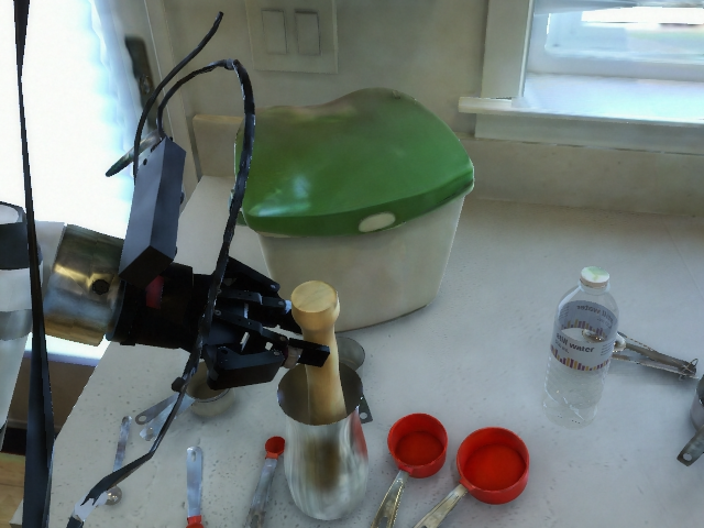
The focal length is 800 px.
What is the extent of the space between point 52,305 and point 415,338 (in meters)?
0.53

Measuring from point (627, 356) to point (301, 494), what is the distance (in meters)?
0.43

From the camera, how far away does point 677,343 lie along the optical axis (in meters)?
0.99

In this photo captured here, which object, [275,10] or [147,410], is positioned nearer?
[147,410]

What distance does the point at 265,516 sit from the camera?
2.710 feet

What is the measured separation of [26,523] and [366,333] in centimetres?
75.2

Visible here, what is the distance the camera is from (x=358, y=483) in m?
0.79

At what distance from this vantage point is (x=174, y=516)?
32.66 inches

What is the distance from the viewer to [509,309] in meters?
1.04

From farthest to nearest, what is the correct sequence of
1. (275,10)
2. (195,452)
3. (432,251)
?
(275,10) → (432,251) → (195,452)

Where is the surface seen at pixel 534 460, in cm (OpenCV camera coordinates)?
(19.7, 21.2, 86.7)

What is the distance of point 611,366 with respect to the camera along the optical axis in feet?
3.16

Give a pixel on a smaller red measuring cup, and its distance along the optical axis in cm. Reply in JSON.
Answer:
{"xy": [422, 449], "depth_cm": 87.3}

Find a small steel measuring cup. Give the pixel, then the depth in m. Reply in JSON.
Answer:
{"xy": [223, 405], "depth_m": 0.917}

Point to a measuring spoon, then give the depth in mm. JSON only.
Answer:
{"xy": [261, 502], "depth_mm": 829}

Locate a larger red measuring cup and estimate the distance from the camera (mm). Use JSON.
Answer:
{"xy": [505, 458], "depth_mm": 853}

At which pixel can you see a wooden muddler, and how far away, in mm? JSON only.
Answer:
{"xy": [308, 305], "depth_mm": 648}

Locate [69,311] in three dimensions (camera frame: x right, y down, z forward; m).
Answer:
(-0.205, 0.035, 0.583)

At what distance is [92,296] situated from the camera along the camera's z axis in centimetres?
58.5

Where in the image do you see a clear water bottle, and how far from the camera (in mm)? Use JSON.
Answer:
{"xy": [584, 314], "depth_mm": 797}

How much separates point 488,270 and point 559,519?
0.38 meters

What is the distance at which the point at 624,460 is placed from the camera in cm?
86.3

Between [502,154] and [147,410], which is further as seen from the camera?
[502,154]
